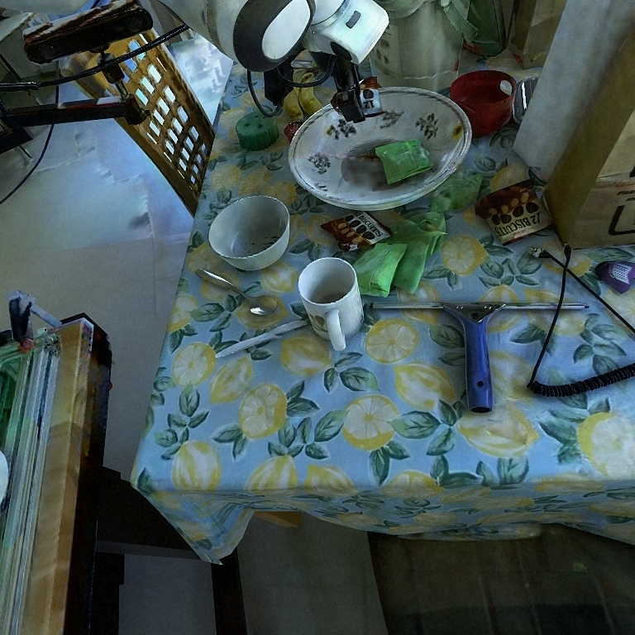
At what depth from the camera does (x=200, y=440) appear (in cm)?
57.8

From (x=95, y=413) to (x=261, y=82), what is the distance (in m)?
0.91

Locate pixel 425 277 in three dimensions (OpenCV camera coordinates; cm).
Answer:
(17.2, -6.4, 64.7)

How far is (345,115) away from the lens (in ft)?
2.10

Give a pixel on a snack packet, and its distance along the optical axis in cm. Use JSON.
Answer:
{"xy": [508, 219], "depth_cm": 64.7}

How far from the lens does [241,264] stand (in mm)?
682

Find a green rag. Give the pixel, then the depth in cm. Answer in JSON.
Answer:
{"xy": [420, 241], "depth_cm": 63.5}

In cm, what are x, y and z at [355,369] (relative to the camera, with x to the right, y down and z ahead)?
(5.6, 7.5, 58.8)

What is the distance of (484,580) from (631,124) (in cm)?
68.5

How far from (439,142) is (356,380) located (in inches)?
19.53

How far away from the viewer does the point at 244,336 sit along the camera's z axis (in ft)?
2.16

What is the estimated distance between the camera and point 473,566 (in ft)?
2.24

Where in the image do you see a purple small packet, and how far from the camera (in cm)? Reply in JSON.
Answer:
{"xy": [613, 276], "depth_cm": 57.1}

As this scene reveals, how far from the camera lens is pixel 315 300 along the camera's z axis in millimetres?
638

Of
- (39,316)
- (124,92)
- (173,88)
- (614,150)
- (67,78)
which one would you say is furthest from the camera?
(173,88)

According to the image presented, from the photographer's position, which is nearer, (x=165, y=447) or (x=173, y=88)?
(x=165, y=447)

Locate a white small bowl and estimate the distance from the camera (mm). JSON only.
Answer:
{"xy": [242, 225], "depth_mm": 765}

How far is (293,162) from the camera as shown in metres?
0.76

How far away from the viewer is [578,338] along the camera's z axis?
54.6 centimetres

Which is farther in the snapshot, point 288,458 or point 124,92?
point 124,92

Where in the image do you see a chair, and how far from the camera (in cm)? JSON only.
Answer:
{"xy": [171, 172], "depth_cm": 112.6}

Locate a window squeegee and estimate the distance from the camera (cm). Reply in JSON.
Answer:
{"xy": [476, 314], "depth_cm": 56.6}

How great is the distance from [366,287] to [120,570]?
3.489ft
